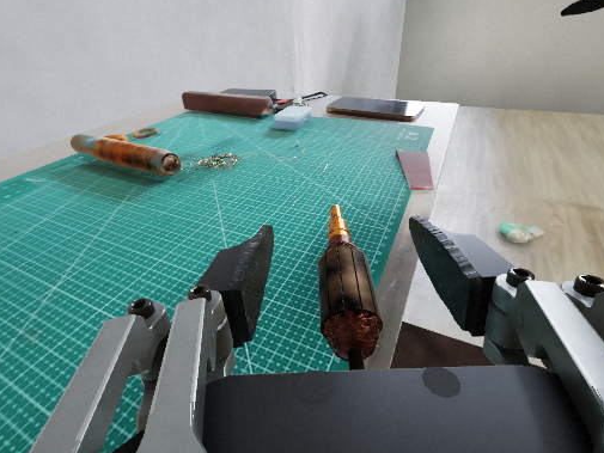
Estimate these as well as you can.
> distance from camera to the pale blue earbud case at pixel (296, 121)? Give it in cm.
Around 44.0 centimeters.
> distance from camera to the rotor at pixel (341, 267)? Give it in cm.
Around 16.2 centimeters.
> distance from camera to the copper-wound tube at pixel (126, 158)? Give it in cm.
Around 34.8 centimeters.
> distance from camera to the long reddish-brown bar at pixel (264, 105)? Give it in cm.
Around 49.4 centimeters.
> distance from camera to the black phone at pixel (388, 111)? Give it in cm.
Around 46.2 centimeters.
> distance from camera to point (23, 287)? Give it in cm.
Around 21.6 centimeters.
